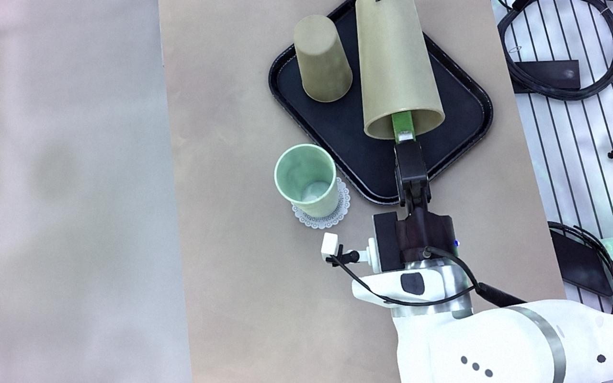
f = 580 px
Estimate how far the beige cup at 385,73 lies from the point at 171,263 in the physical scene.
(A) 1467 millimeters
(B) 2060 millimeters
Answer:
A
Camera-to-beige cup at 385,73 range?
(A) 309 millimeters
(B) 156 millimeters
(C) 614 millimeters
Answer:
C
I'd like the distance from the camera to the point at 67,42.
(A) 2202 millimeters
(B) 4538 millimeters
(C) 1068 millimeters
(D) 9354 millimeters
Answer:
A
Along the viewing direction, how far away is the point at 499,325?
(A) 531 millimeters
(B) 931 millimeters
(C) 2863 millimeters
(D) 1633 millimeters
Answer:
A
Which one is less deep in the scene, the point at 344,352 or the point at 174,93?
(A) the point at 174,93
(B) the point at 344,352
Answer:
B
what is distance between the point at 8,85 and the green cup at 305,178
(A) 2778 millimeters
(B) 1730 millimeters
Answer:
B
